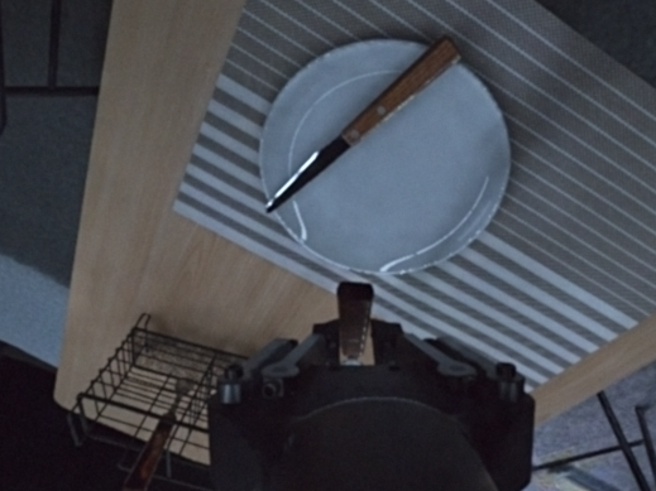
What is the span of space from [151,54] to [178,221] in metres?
0.157

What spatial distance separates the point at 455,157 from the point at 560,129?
0.255 ft

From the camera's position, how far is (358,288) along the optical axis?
7.58 inches

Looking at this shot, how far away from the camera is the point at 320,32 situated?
0.307 meters

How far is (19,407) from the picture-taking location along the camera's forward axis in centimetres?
128.5

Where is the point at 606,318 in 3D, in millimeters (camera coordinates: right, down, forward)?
(276, 73, 405)

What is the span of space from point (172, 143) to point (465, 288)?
1.023ft

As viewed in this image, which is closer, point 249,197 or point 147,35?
point 147,35

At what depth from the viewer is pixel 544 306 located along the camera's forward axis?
1.343 ft

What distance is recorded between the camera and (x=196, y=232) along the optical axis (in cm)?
43.5

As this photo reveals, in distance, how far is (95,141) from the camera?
394mm

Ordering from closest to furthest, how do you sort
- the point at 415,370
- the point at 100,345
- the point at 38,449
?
the point at 415,370, the point at 100,345, the point at 38,449

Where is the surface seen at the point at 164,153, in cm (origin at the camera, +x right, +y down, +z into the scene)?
(-15.0, -8.4, 38.8)

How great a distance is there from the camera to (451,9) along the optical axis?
286mm

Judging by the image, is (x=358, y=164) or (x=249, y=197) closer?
(x=358, y=164)

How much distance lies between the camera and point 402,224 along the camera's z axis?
0.379 m
